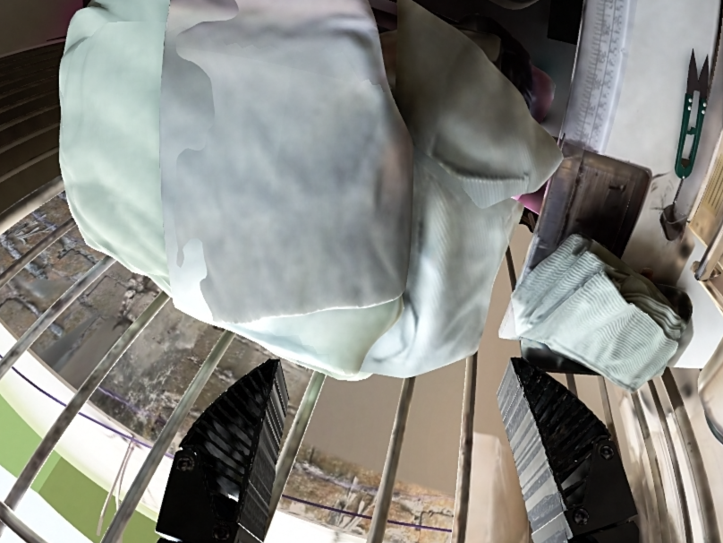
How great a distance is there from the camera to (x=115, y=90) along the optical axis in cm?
19.7

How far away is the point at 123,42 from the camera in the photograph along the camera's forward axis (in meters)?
0.176

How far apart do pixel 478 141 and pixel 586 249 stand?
0.611 feet

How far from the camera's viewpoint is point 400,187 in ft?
0.596

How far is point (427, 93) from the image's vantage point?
171 mm

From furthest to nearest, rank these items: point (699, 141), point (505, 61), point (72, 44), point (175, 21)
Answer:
point (505, 61) → point (699, 141) → point (72, 44) → point (175, 21)

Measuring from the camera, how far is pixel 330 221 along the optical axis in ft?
0.666

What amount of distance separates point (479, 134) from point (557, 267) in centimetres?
18.6

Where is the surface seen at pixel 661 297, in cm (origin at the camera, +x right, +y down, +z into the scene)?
(31.6, 3.1, 27.9)

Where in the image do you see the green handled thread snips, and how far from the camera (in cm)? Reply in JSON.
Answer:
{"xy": [685, 166], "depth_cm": 23.1}

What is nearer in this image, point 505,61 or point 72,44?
point 72,44

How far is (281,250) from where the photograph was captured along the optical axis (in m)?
0.224

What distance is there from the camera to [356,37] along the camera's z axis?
0.463ft

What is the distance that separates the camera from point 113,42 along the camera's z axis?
0.581ft

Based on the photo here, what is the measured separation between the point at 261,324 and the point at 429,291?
0.460ft

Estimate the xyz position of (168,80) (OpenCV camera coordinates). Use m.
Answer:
(-0.121, -0.117, 0.175)

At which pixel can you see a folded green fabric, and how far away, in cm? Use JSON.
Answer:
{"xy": [609, 333], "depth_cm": 28.7}

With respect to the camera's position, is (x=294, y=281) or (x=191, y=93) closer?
(x=191, y=93)

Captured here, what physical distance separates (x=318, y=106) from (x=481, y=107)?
0.091m

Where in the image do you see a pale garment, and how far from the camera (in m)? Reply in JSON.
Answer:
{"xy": [264, 8], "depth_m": 0.142}
